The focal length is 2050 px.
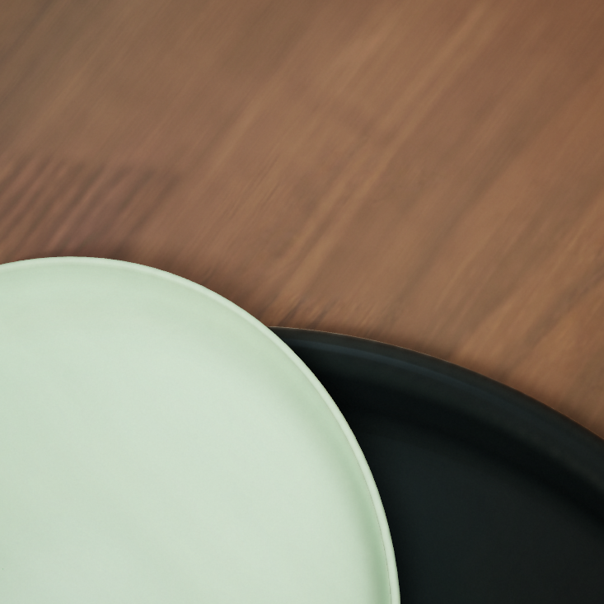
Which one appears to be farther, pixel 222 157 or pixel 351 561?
pixel 222 157

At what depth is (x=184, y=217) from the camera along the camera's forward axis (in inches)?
21.63

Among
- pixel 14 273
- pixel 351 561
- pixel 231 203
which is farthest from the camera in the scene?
pixel 231 203

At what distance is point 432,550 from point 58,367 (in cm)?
10.5

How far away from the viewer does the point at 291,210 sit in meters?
0.536

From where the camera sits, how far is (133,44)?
1.907ft

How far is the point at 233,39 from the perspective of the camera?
1.861 ft

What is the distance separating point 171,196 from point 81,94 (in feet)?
0.161

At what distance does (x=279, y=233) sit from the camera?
0.535 m

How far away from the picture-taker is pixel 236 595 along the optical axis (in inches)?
18.67

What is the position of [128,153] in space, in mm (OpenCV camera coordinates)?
(-48, -41, 566)

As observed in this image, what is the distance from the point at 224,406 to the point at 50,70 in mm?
147

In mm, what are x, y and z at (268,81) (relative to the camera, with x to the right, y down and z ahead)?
(-9, -60, 556)

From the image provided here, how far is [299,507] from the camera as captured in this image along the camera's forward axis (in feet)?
1.557

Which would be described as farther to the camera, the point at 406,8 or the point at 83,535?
the point at 406,8

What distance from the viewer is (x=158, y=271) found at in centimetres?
48.4

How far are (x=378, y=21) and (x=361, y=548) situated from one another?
156mm

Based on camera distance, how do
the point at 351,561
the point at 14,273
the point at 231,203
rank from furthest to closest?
1. the point at 231,203
2. the point at 14,273
3. the point at 351,561

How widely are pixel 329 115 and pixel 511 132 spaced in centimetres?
5.2

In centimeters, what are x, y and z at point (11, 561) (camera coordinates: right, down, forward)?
(-7.0, 6.3, 49.8)

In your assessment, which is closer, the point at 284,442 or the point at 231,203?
the point at 284,442

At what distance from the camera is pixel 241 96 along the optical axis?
21.97 inches
